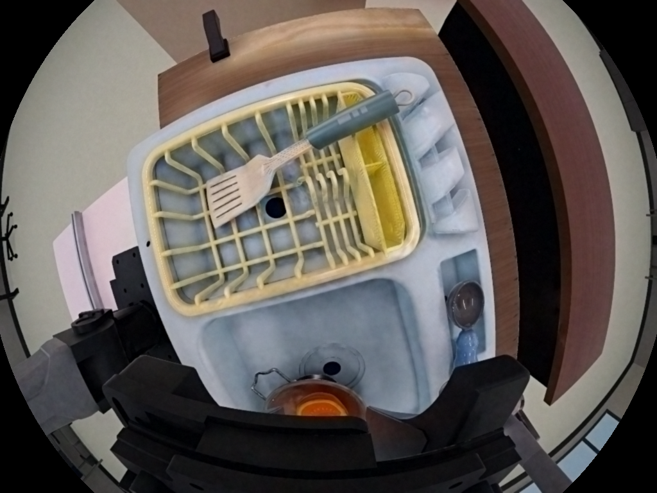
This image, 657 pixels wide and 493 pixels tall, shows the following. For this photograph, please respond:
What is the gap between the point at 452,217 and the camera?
0.13 metres

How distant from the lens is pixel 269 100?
0.447 feet

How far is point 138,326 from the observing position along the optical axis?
0.632ft

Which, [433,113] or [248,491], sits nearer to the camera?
[248,491]

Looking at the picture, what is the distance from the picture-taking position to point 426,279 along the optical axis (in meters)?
0.15

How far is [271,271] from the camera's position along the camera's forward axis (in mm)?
173

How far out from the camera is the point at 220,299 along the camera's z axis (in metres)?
0.14

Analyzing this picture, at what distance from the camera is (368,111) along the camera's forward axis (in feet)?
0.38

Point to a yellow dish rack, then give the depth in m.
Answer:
[389,224], 0.158 m

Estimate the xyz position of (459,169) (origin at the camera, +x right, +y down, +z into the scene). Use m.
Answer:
(0.083, -0.049, 0.127)

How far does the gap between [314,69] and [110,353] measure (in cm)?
28.7

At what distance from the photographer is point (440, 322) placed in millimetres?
154

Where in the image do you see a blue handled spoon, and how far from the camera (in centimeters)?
(465, 312), 16.1 centimeters

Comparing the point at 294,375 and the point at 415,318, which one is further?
the point at 294,375

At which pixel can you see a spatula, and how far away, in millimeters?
[380,104], 113 millimeters

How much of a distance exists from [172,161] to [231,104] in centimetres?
6.2

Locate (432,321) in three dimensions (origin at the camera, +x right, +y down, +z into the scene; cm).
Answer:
(7.6, 5.5, 15.4)

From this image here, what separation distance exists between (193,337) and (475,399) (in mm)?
186

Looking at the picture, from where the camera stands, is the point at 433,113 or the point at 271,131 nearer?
the point at 433,113

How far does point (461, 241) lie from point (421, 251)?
0.03m
